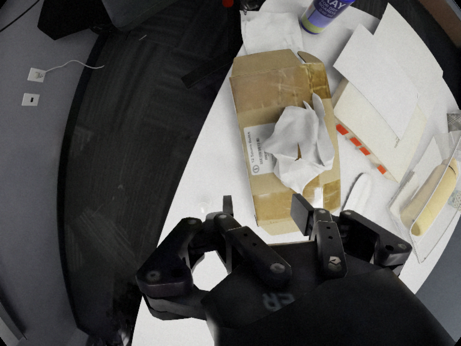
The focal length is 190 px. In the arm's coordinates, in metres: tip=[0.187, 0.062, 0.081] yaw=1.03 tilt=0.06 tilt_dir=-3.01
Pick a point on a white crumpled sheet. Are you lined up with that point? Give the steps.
White crumpled sheet: pixel (303, 125)
Where the gripper would land: (247, 169)
Error right in the image ≈ 0.073 m
Error up in the image ≈ 0.072 m
Image right, in the arm's axes = (cos(yaw), sin(yaw)) = (cos(1.03), sin(1.03)) = (0.515, 0.857)
Image up, in the arm's axes = (-sin(yaw), cos(yaw)) = (-0.857, 0.515)
Move = error right * image right + error up * image up = 0.073 * (0.515, 0.857) + 0.072 * (-0.857, 0.515) = (-0.024, 0.100) m
Target = tip + move = (0.187, 0.062) + (-0.024, 0.100) = (0.163, 0.162) m
Length of the move = sqrt((-0.024)^2 + 0.100^2) = 0.103 m
Lined up (within 0.02 m)? 0.103 >= 0.02, so no
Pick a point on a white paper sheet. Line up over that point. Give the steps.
White paper sheet: pixel (365, 74)
Where the gripper would land: (247, 169)
Error right in the image ≈ 0.227 m
Error up in the image ≈ 0.184 m
Image right, in the arm's axes = (cos(yaw), sin(yaw)) = (cos(1.03), sin(1.03)) = (0.515, 0.857)
Image up, in the arm's axes = (-sin(yaw), cos(yaw)) = (-0.857, 0.515)
Move = error right * image right + error up * image up = 0.227 * (0.515, 0.857) + 0.184 * (-0.857, 0.515) = (-0.041, 0.289) m
Target = tip + move = (0.187, 0.062) + (-0.041, 0.289) = (0.146, 0.351) m
Length of the move = sqrt((-0.041)^2 + 0.289^2) = 0.292 m
Lined up to begin with (within 0.02 m)? 0.292 >= 0.02, so no
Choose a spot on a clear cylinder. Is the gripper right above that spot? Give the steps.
Clear cylinder: pixel (207, 201)
Where the gripper would land: (247, 169)
Error right in the image ≈ -0.067 m
Error up in the image ≈ -0.062 m
Image right, in the arm's axes = (cos(yaw), sin(yaw)) = (cos(1.03), sin(1.03)) = (0.515, 0.857)
Image up, in the arm's axes = (-sin(yaw), cos(yaw)) = (-0.857, 0.515)
Move = error right * image right + error up * image up = -0.067 * (0.515, 0.857) + (-0.062) * (-0.857, 0.515) = (0.019, -0.089) m
Target = tip + move = (0.187, 0.062) + (0.019, -0.089) = (0.206, -0.027) m
Length of the move = sqrt(0.019^2 + (-0.089)^2) = 0.091 m
Lined up (within 0.02 m)? 0.091 >= 0.02, so no
